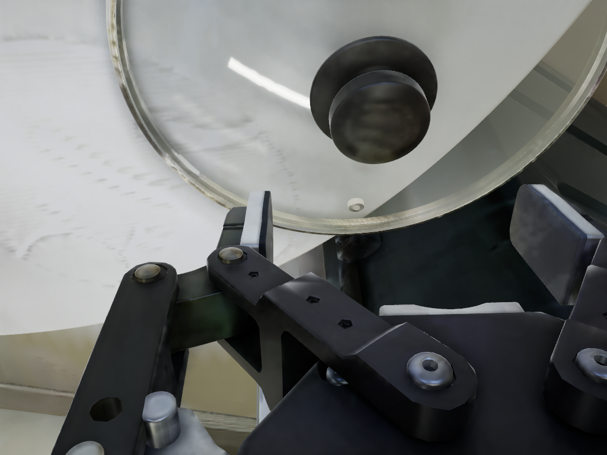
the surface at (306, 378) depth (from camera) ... 85 millimeters.
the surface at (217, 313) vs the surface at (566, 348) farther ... The surface at (217, 313).
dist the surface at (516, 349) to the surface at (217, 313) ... 64 millimeters.
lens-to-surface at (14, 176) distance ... 302 millimeters.
